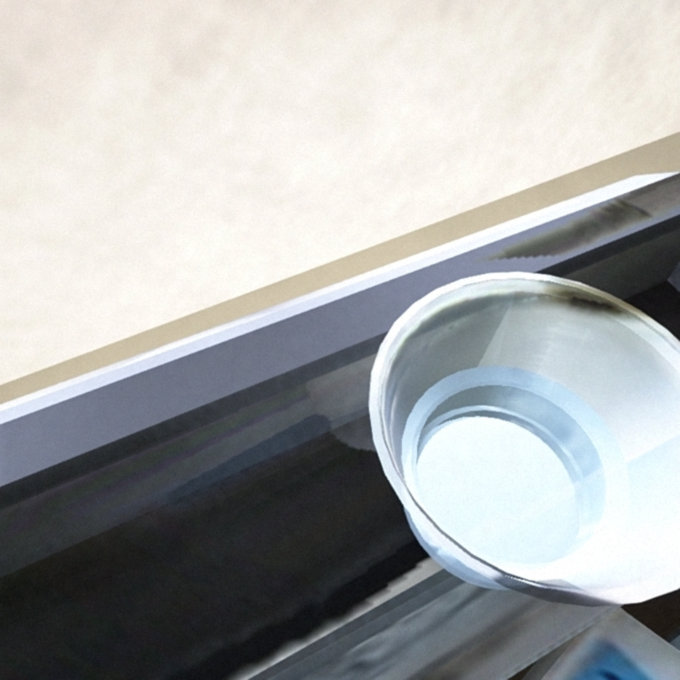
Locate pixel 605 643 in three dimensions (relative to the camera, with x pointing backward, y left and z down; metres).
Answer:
(-0.218, -0.104, 0.119)

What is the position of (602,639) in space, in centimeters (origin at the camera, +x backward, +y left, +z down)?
(-21.9, -10.3, 11.8)

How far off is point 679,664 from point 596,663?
32mm

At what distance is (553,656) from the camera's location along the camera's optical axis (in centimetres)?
22.0

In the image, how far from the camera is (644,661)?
0.214m

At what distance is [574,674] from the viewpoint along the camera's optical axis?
0.694 feet

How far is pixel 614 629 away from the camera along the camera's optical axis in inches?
8.70

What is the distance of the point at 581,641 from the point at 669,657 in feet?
0.109

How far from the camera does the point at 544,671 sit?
214 mm

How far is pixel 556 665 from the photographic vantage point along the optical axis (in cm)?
21.3

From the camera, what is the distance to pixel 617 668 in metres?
0.213

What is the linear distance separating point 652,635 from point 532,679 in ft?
0.167

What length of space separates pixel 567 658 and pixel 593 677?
0.035 feet

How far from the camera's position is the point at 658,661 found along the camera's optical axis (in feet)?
0.703
